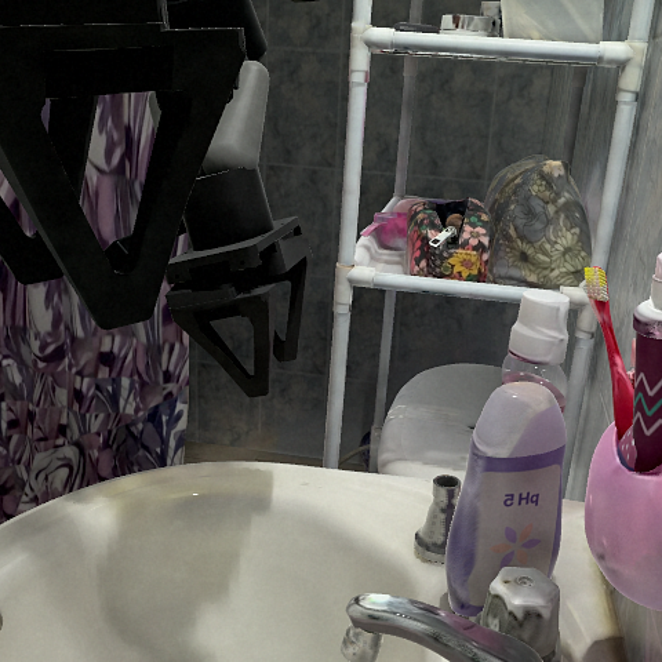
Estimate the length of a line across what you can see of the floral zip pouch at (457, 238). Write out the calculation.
Physical span ≈ 9.0 cm
Edges: (407, 235), (493, 241)
Span in pixels = √((493 - 407)² + (241 - 235)²) = 86 px
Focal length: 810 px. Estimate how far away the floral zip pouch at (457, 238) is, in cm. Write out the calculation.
Depth = focal length · physical span / span in pixels = 810 · 9.0 / 86 = 84.8 cm
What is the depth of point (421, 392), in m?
1.154
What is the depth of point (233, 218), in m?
0.517
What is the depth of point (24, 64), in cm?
16.7
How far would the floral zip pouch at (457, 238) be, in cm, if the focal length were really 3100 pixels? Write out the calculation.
Depth = focal length · physical span / span in pixels = 3100 · 9.0 / 86 = 324.4 cm
